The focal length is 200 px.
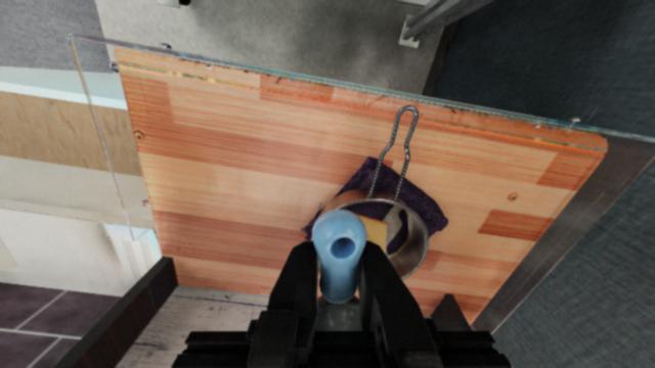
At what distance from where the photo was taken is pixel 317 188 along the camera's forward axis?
19.3 centimetres

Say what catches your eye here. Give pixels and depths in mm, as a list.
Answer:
- silver metal pan [406,256]: 194 mm

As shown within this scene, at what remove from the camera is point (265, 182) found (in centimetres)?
19.1

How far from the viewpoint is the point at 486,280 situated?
0.24 metres

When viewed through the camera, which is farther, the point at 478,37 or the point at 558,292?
the point at 478,37

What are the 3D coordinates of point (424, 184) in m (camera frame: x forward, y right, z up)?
(0.189, 0.090, 0.000)

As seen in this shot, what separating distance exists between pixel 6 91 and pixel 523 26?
77.8cm

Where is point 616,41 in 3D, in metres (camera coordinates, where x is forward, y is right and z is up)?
(0.227, 0.322, 0.159)

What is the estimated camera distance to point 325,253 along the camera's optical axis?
0.270ft

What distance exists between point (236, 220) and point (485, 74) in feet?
1.74

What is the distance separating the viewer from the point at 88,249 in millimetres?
230

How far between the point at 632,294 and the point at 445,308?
0.16 metres

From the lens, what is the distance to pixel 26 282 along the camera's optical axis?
255 millimetres

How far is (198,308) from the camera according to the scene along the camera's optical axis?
0.762ft

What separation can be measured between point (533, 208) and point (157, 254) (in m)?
0.40

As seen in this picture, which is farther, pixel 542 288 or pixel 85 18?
pixel 85 18

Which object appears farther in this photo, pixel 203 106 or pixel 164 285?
pixel 164 285

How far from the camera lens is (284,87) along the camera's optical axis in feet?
0.51
